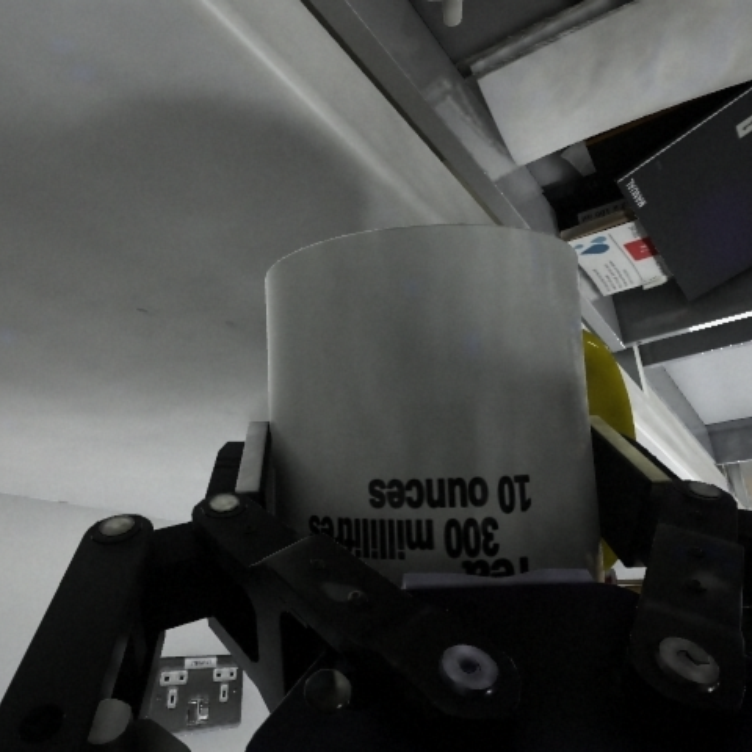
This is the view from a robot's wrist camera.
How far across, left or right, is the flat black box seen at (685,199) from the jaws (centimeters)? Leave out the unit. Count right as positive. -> 25.5
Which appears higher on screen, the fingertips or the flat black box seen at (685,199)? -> The flat black box seen at (685,199)
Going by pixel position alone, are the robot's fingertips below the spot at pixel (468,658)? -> No
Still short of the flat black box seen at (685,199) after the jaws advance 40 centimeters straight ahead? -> No
